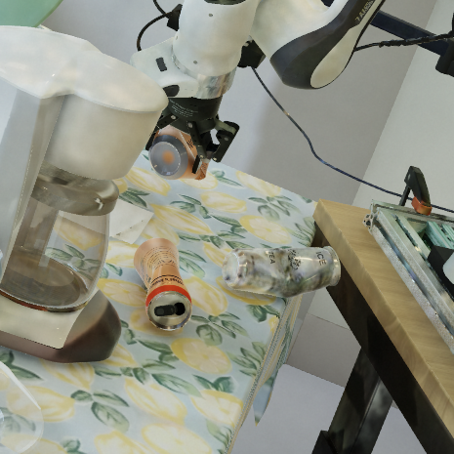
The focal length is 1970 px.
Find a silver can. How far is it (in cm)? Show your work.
Location: (308, 272)
Edges: (222, 273), (340, 271)
Apparent span = √((340 - 222)² + (273 - 271)²) = 118 px
Real span ≈ 15.8 cm
Distance = focal length · real span / apparent span = 1970 · 15.8 / 118 = 263.8 cm
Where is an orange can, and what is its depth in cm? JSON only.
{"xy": [166, 299], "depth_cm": 233.6}
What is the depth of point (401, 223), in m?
2.732
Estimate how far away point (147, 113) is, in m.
2.127
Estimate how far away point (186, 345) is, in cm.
235.1
